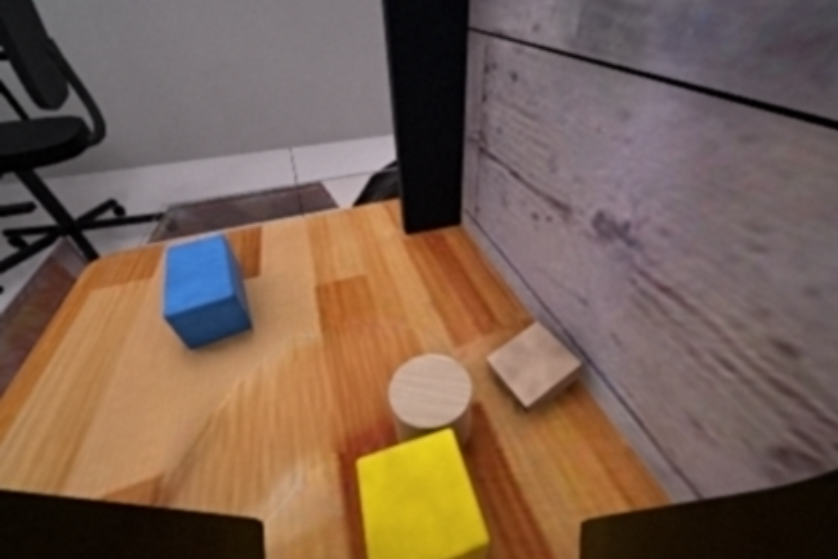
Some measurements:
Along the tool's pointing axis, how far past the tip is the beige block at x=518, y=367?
7.5 cm
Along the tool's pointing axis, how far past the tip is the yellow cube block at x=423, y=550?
0.6 cm
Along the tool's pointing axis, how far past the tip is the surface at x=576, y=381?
8.2 cm
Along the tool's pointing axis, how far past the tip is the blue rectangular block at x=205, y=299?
8.8 cm
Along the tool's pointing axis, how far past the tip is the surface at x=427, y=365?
5.5 cm
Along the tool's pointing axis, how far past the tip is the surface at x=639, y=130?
2.9 cm
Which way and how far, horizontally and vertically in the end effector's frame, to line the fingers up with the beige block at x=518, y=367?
right: 3.5 cm / up: 1.6 cm
